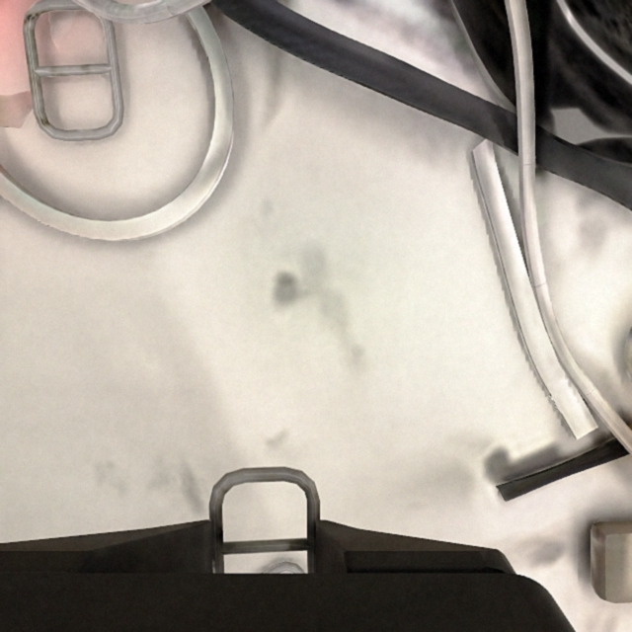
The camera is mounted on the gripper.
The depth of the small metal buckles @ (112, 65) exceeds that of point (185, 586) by 0.114 m.
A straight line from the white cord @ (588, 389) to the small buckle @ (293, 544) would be 0.097 m long.
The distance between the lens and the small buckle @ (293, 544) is 0.142 m.
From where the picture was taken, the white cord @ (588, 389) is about 0.185 m away.
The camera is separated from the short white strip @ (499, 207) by 0.186 m.
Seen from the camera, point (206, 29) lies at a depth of 0.177 m.
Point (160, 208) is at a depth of 0.180 m.
